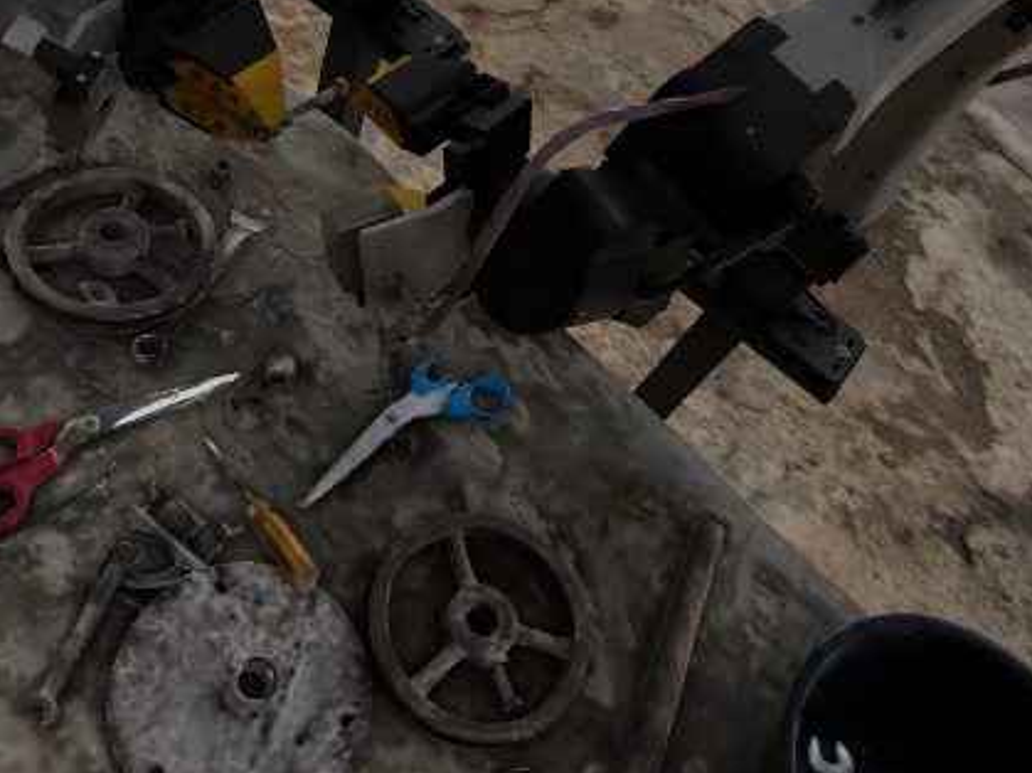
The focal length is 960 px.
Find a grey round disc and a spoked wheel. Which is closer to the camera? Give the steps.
Grey round disc: at (161, 658), depth ≈ 56.1 cm
Spoked wheel: at (112, 244), depth ≈ 69.0 cm
Compare the depths: 56.1 < 69.0
Closer to the camera: grey round disc
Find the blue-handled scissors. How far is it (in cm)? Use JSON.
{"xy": [434, 395], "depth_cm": 71.4}
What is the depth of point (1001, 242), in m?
1.96
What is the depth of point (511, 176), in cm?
49.7
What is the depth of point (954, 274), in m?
1.82
